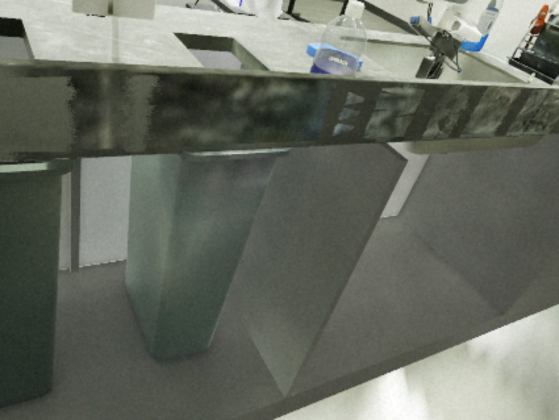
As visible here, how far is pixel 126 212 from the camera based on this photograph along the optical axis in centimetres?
130.2

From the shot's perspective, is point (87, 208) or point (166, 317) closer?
point (166, 317)

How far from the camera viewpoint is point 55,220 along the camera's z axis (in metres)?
0.73

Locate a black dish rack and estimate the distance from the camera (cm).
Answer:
(546,42), 138.0 cm

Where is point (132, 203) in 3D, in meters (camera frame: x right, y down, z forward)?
(-0.373, -0.017, 1.140)

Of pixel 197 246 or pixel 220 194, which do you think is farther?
pixel 197 246

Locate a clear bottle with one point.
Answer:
(345,49)

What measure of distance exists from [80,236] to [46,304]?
0.46m

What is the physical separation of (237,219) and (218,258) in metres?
0.11

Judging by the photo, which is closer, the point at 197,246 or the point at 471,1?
the point at 197,246

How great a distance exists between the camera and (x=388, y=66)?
137.3 centimetres

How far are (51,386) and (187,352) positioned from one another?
1.071ft

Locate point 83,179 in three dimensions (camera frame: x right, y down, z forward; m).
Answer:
(-0.510, -0.079, 1.164)

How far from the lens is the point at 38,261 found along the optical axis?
764 mm

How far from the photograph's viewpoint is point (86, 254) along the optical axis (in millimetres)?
1325

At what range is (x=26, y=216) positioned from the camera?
69.6 centimetres

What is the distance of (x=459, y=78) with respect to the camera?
1.50 metres

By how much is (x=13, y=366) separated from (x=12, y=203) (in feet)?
1.40

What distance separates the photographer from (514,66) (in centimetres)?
144.9
